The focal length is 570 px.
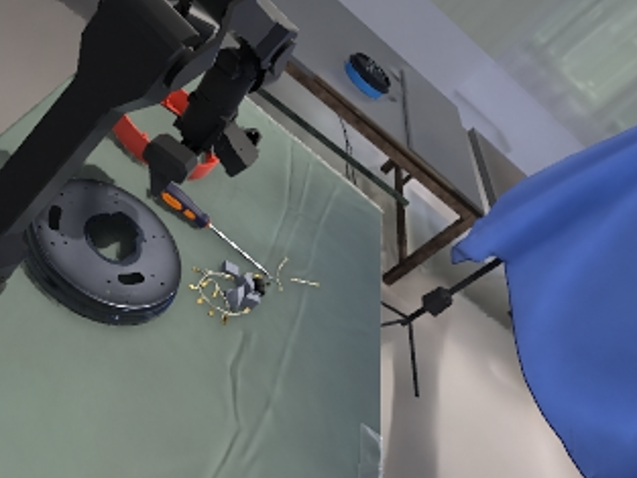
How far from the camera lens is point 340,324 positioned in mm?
1058

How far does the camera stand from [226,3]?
1.548 ft

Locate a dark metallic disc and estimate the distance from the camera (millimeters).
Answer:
(86,285), 662 millimeters

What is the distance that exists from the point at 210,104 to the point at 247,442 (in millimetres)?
439

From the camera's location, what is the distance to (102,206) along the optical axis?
0.765 metres

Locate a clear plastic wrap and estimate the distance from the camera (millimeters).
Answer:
[365,470], 847 millimeters

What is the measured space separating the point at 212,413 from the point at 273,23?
0.476 metres

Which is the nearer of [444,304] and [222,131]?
[222,131]

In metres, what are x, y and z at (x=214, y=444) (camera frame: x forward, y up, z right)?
(0.691, -0.262, -0.132)

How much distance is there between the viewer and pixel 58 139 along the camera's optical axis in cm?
43.6

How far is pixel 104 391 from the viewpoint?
624mm

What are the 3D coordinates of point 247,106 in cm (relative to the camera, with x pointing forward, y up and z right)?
(134.9, 30.9, -17.4)

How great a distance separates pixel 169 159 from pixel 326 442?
18.64 inches

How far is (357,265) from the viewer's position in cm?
124.0

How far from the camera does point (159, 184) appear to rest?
0.739 metres

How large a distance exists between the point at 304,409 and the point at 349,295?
335 mm

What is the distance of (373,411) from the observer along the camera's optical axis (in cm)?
96.4

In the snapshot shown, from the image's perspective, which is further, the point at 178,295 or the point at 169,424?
the point at 178,295
